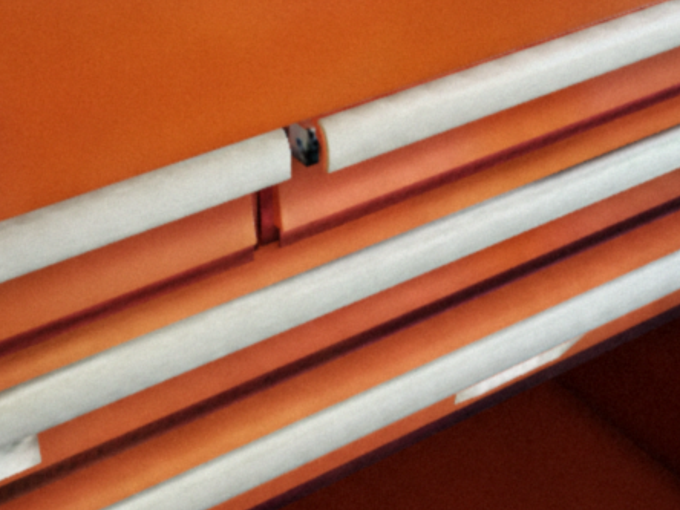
Question: Please identify which of the surface at (x=515, y=472) and the drawer seen at (x=405, y=259) is nearest the camera.
(1) the drawer seen at (x=405, y=259)
(2) the surface at (x=515, y=472)
Answer: (1) the drawer seen at (x=405, y=259)

Question: Depth of the surface at (x=121, y=458) from the viewer?
(1) 491 millimetres
(2) 348 millimetres
(3) 692 millimetres
(4) 247 millimetres
Answer: (2) 348 millimetres

Question: does the surface at (x=14, y=311) exceed 100 millimetres in distance from the camera
(1) Yes
(2) No
Answer: (1) Yes

Question: i need the depth for the surface at (x=587, y=26)
(1) 868 millimetres
(2) 345 millimetres
(3) 217 millimetres
(4) 547 millimetres
Answer: (2) 345 millimetres

Question: What's the distance from my viewpoint to the surface at (x=627, y=16)?
(1) 349 millimetres
(2) 591 millimetres
Answer: (1) 349 millimetres

